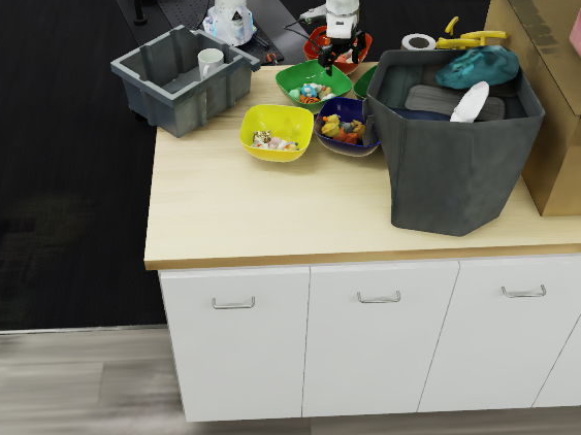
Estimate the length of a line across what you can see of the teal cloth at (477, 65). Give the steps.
Real size ≈ 19.0 cm
Opposite edges: (437, 71), (518, 61)
Size in pixels = √((518 - 437)² + (71 - 61)²) = 82 px
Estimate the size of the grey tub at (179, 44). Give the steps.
Real size ≈ 37.8 cm
Opposite edges: (131, 108), (240, 49)
Size in pixels = √((240 - 131)² + (108 - 49)²) = 124 px
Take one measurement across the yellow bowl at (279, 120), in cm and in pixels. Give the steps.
Real size ≈ 19.7 cm
Opposite edges: (240, 128), (310, 137)
Size in pixels = √((310 - 240)² + (137 - 128)²) = 71 px
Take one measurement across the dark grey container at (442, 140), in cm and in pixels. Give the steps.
Real size ≈ 39.7 cm
Opposite edges: (363, 116), (524, 166)
Size in pixels = √((524 - 363)² + (166 - 116)²) = 169 px
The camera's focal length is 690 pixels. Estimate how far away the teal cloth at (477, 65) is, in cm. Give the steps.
Distance from the camera = focal length · real size / size in pixels = 690 · 19.0 / 82 = 159.9 cm
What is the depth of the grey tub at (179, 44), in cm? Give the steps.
Distance from the camera = focal length · real size / size in pixels = 690 · 37.8 / 124 = 210.3 cm
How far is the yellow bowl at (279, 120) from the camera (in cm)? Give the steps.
Distance from the camera = focal length · real size / size in pixels = 690 · 19.7 / 71 = 191.5 cm
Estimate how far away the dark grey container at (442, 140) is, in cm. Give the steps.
Distance from the camera = focal length · real size / size in pixels = 690 · 39.7 / 169 = 162.1 cm
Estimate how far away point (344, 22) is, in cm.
182.0
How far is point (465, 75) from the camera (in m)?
1.669
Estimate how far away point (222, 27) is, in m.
2.432
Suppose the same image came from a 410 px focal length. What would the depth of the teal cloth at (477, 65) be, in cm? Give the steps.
Distance from the camera = focal length · real size / size in pixels = 410 · 19.0 / 82 = 95.0 cm
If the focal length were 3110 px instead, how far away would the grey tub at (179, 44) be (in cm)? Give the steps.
Distance from the camera = focal length · real size / size in pixels = 3110 · 37.8 / 124 = 948.0 cm
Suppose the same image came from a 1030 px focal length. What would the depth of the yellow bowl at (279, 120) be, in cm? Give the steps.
Distance from the camera = focal length · real size / size in pixels = 1030 · 19.7 / 71 = 285.8 cm
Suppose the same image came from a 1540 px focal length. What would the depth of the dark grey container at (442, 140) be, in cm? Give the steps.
Distance from the camera = focal length · real size / size in pixels = 1540 · 39.7 / 169 = 361.8 cm
